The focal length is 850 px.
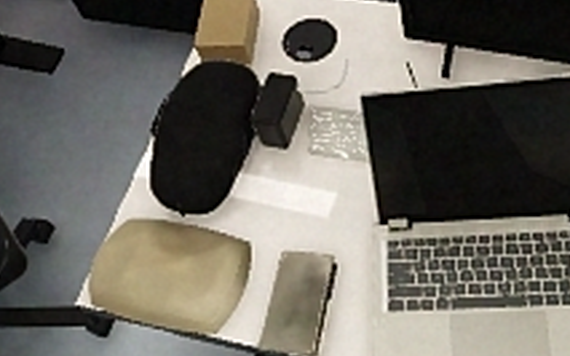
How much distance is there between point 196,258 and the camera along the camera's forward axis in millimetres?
1169

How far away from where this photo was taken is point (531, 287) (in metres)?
1.054

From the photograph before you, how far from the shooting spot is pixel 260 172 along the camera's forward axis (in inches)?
49.34

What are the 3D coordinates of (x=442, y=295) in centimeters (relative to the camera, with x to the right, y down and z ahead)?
(20.4, 15.2, 107.5)

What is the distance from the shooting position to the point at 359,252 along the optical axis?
3.775ft

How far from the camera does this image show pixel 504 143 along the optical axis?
103.3 centimetres

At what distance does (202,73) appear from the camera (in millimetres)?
1263

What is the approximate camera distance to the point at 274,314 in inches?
44.04

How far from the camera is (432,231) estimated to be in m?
1.127

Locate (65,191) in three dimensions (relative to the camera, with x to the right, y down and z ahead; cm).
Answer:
(-57.5, 3.7, 230.0)

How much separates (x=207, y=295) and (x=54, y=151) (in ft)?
4.510
